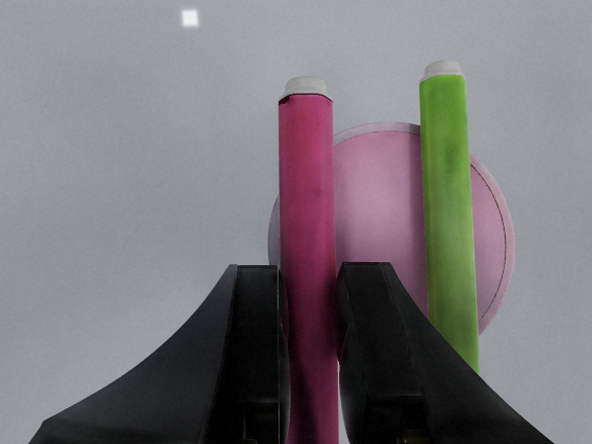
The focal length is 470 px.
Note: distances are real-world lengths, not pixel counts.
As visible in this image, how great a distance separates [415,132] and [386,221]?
1.21 inches

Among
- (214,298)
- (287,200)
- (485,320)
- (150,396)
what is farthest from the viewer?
(485,320)

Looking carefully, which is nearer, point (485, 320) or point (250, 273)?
point (250, 273)

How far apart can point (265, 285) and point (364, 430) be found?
1.52 inches

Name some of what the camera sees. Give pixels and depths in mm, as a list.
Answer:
- green marker (447,254): 136 mm

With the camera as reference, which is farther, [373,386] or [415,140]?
[415,140]

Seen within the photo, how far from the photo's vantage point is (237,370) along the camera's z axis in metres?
0.085

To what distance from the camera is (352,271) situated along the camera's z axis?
114mm

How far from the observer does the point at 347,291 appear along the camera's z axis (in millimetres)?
108

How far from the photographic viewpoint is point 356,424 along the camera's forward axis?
83 millimetres

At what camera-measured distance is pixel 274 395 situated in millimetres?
80

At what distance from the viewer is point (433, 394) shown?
0.078 metres

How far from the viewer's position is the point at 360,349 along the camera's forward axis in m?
0.090

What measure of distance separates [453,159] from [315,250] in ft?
0.176

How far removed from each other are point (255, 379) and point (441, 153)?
0.089 metres

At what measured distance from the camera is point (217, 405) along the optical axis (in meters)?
0.070

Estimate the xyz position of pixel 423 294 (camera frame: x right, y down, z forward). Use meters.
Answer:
(0.041, 0.023, 0.149)

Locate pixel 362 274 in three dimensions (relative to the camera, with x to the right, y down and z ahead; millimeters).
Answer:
(16, 13, 113)
